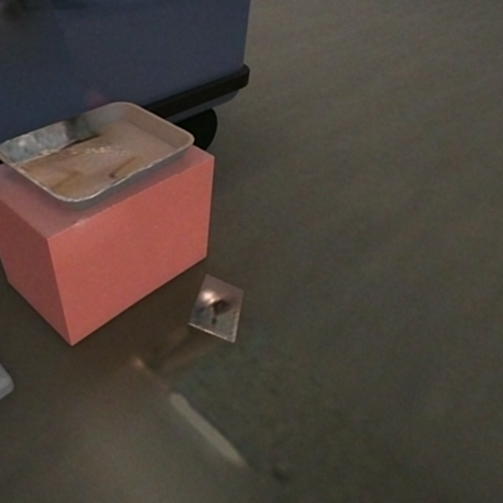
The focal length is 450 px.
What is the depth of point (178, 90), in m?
0.829
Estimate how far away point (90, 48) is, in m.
0.654
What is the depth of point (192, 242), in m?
0.717
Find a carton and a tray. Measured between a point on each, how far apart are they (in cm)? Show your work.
Carton: pixel (44, 238), depth ≈ 49.7 cm
Tray: pixel (114, 141), depth ≈ 65.1 cm
Offset in the image plane ≈ 14.7 cm
Depth offset = 65.1 - 49.7 = 15.4 cm
Distance = sqrt(offset in the image plane^2 + depth offset^2) = sqrt(14.7^2 + 15.4^2) = 21.3 cm
